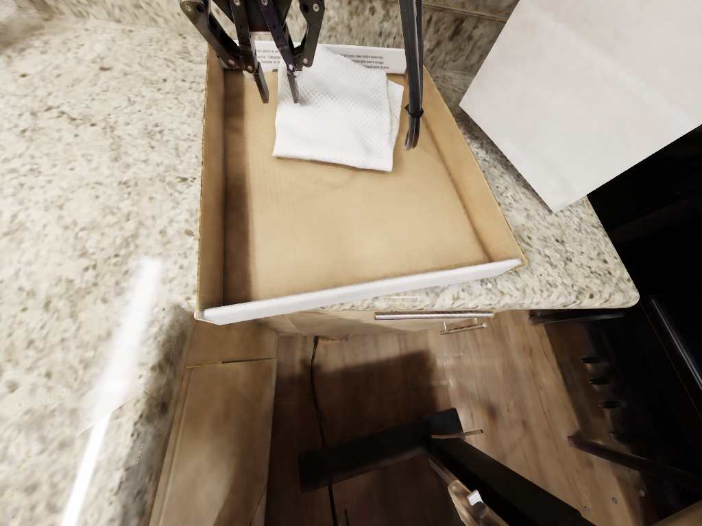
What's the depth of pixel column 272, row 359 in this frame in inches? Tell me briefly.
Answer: It's about 30.9 inches away.
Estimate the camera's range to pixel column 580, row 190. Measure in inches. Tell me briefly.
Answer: 11.5 inches, roughly.
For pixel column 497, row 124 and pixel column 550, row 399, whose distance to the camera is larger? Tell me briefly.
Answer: Farther: pixel column 550, row 399
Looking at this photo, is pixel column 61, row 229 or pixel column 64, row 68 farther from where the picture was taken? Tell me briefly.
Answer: Pixel column 64, row 68 sits farther back.
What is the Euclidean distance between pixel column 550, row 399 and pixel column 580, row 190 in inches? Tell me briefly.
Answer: roughly 49.4 inches
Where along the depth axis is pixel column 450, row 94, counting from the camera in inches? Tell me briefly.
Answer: The camera is 16.4 inches from pixel column 450, row 94.
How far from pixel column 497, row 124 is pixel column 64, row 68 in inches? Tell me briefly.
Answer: About 24.9 inches.
